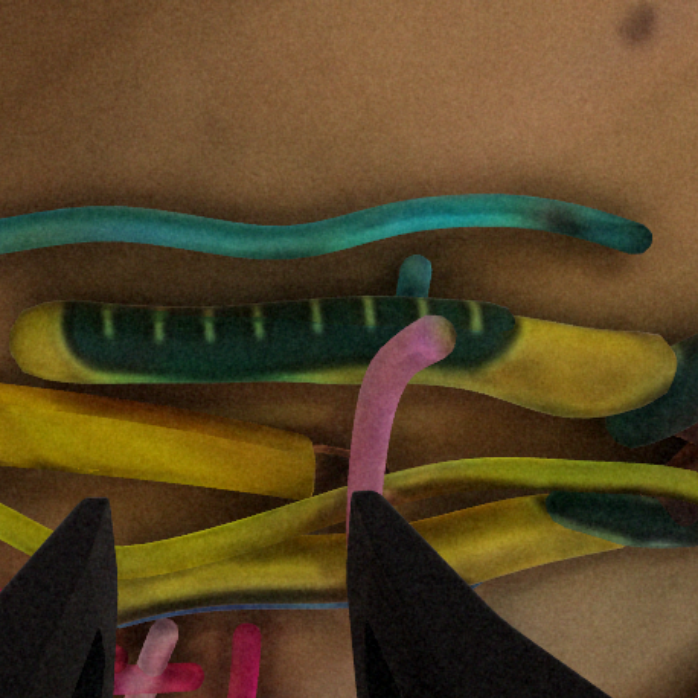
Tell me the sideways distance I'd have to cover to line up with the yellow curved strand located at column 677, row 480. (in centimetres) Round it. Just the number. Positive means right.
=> 9
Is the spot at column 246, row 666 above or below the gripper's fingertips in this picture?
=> Below.
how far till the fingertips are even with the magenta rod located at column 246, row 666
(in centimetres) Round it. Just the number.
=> 7
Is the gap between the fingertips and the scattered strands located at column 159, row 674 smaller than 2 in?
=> No.
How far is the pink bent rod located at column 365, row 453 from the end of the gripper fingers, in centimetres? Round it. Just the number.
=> 6
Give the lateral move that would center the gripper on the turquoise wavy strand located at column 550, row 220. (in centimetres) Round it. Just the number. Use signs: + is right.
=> 6
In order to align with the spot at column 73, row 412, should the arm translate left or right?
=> left
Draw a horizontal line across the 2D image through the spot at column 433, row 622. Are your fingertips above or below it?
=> Above.
